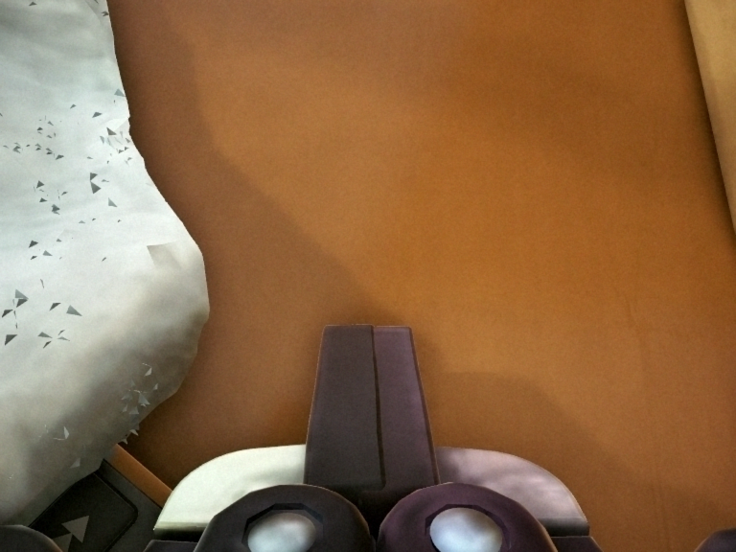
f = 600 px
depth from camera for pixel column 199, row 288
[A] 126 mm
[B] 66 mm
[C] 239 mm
B
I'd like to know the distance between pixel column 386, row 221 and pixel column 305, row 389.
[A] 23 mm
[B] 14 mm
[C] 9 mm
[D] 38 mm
D
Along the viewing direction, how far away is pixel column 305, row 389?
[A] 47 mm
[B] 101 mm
B
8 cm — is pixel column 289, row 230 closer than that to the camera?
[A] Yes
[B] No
B
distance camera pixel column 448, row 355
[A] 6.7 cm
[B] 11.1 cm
B
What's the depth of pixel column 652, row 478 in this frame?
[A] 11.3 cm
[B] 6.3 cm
A
